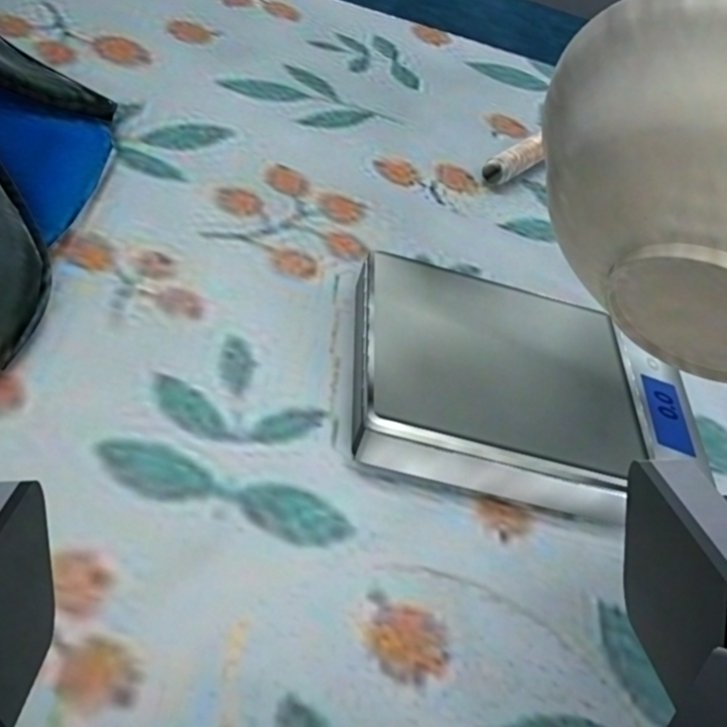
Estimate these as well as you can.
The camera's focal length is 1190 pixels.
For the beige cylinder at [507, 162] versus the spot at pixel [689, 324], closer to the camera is the spot at pixel [689, 324].
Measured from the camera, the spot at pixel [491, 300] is 17.4 inches away.
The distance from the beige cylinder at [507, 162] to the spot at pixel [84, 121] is 7.5 inches.
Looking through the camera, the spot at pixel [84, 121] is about 19.2 inches away.
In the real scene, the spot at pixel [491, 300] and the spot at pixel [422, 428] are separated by 3.4 inches, point to point.
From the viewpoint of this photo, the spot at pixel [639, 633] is 5.7 inches away.
